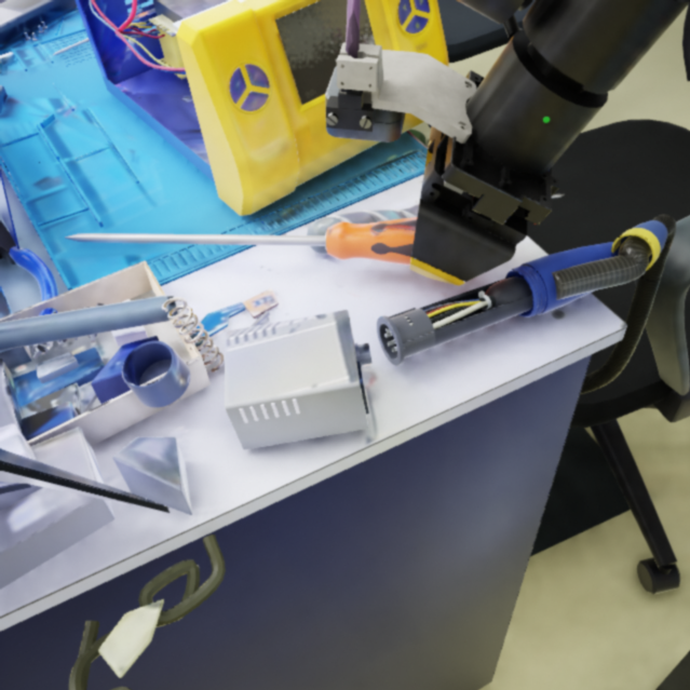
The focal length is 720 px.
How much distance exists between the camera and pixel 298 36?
0.474 m

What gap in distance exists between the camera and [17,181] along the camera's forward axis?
0.577 m

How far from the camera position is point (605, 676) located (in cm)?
99.9

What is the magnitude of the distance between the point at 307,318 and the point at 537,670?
32.36 inches

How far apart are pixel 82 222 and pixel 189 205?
3.13 inches

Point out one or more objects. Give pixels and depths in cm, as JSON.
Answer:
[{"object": "light grey metal box", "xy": [276, 378], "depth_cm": 37.4}, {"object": "large orange screwdriver", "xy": [338, 235], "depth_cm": 45.6}, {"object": "blue black cable connector", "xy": [465, 310], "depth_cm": 41.9}, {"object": "small flat tan block", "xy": [259, 303], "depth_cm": 47.0}, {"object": "short hollow blue cylinder", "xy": [140, 362], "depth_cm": 40.4}, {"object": "grey wedge", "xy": [162, 467], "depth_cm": 36.2}]

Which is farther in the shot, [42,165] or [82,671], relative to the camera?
[42,165]

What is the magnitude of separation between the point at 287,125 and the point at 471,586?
1.491 ft

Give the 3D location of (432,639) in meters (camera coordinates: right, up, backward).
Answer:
(0.089, -0.300, -0.738)

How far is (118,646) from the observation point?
1.097ft

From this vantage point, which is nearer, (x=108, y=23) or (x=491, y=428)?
(x=491, y=428)

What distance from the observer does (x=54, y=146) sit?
0.609 metres

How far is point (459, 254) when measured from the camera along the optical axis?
40.4cm

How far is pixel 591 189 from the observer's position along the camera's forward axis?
3.216ft

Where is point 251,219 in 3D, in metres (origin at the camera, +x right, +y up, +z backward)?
(-0.068, 0.091, -0.527)

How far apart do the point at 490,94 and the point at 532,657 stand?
2.919ft

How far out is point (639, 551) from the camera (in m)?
1.116
